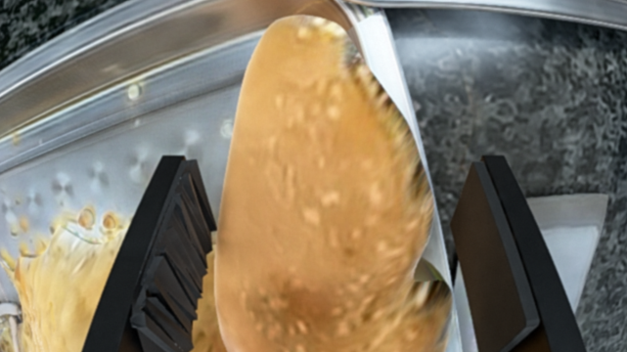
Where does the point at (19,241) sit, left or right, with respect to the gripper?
left
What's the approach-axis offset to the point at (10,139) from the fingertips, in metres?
0.043 m
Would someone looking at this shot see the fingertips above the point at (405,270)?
yes
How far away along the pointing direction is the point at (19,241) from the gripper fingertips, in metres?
0.013 m
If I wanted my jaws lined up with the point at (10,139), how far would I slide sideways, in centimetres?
16.5 cm to the left
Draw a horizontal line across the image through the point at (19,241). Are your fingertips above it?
yes
